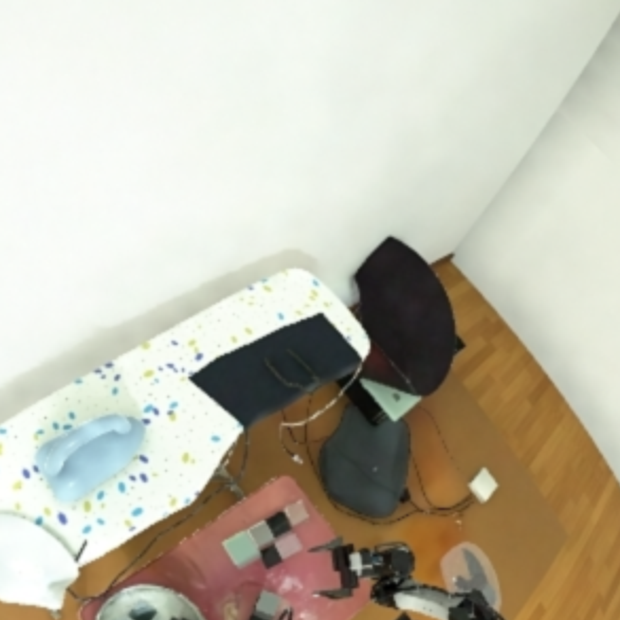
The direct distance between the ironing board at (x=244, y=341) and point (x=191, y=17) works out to 71 centimeters.
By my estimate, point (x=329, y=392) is 223 centimeters from the camera.
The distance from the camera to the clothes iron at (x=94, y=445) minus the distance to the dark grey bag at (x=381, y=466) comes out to -126 centimeters.
